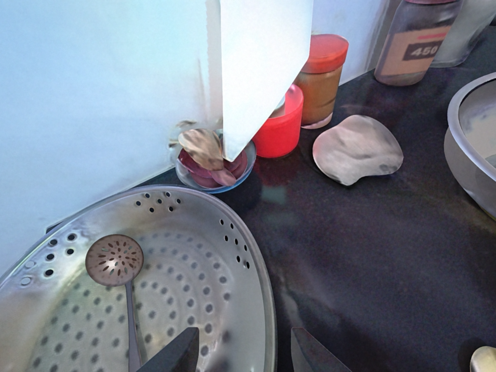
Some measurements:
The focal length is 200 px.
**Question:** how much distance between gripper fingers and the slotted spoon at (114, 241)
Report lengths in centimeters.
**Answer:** 23.2 centimeters

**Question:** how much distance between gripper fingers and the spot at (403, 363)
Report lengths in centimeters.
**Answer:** 18.6 centimeters

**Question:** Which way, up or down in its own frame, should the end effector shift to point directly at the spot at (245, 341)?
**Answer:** down

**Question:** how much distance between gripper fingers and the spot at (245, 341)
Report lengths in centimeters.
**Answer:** 13.5 centimeters

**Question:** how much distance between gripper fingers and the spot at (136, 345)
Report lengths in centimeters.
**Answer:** 18.9 centimeters

